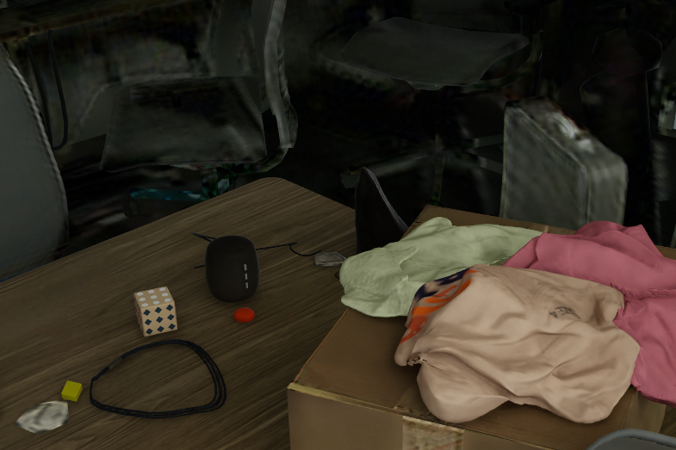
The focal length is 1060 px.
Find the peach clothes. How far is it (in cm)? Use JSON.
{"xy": [591, 366], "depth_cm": 110.3}
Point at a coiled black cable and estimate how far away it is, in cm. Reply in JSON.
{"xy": [174, 412], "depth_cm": 153.5}
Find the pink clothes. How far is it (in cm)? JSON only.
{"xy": [657, 297], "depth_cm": 116.9}
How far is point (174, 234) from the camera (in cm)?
203.4
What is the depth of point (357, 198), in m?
1.832
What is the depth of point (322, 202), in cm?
212.2
